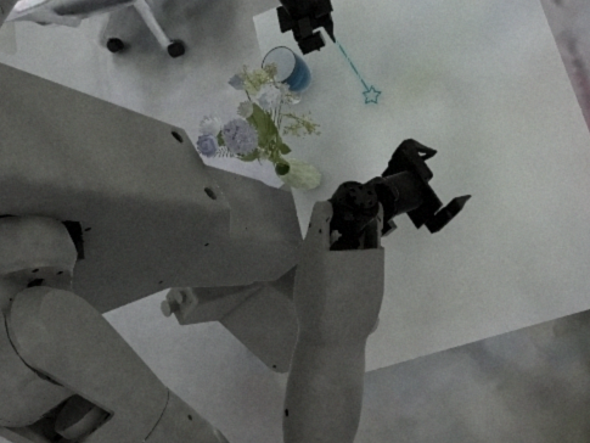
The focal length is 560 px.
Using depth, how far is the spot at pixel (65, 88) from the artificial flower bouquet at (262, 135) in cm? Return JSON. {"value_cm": 31.0}
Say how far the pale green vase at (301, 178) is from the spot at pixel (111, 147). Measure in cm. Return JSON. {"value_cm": 38.2}
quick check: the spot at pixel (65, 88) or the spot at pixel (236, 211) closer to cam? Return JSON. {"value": "spot at pixel (65, 88)"}
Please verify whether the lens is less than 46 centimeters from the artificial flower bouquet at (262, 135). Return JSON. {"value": false}
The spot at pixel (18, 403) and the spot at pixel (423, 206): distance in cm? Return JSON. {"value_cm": 50.5}
